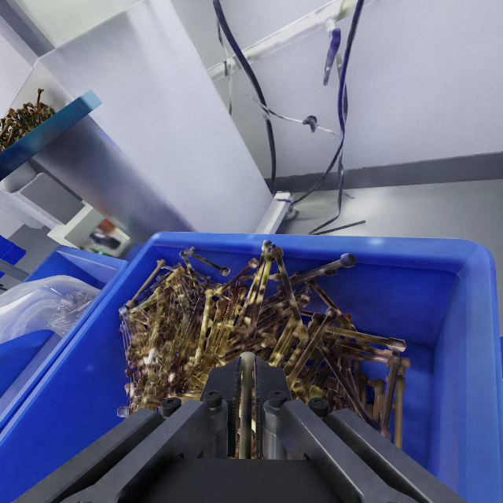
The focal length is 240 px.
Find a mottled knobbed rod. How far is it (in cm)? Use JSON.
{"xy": [244, 318], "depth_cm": 22.3}
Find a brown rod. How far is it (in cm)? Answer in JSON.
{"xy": [247, 453], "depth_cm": 10.7}
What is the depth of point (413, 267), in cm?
17.9
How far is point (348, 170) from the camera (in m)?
1.098
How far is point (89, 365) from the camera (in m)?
0.328
